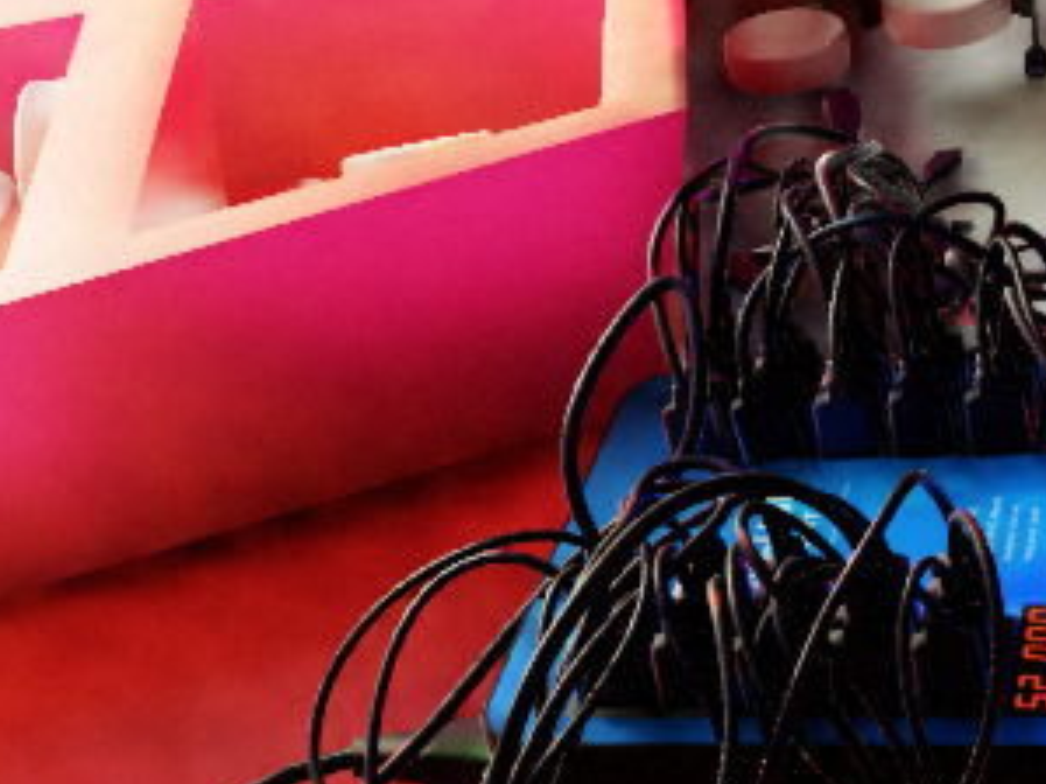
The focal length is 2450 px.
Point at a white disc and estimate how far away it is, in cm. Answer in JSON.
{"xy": [960, 8], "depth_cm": 89.7}
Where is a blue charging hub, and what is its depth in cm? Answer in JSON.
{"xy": [925, 666], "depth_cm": 54.2}
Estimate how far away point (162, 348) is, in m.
0.678
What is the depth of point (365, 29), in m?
0.800
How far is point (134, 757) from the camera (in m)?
0.653
